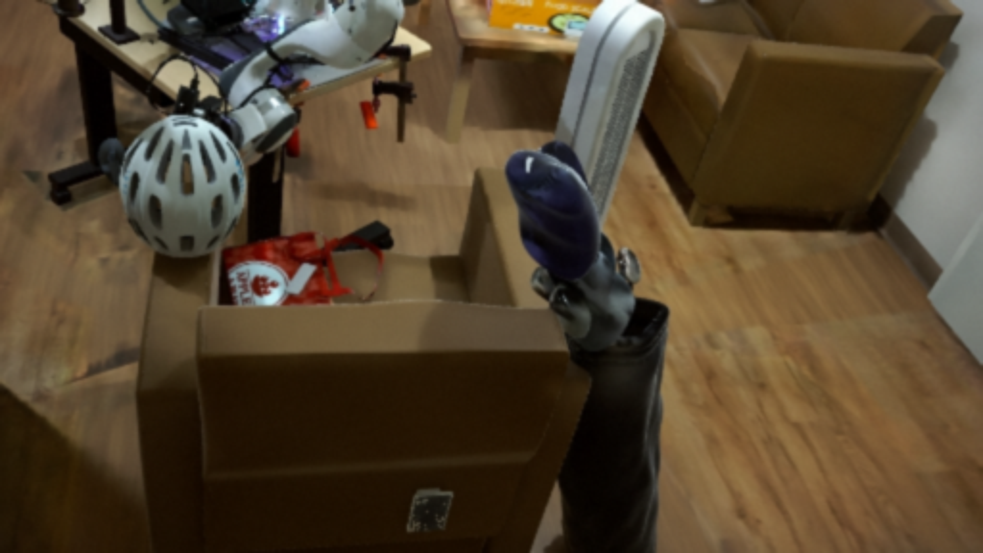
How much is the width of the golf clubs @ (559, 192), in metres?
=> 0.12 metres.
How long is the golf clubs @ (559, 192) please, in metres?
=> 0.36 metres.
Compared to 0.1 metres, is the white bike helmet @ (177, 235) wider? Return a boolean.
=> True
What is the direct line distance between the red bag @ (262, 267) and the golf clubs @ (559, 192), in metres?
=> 0.89 metres.
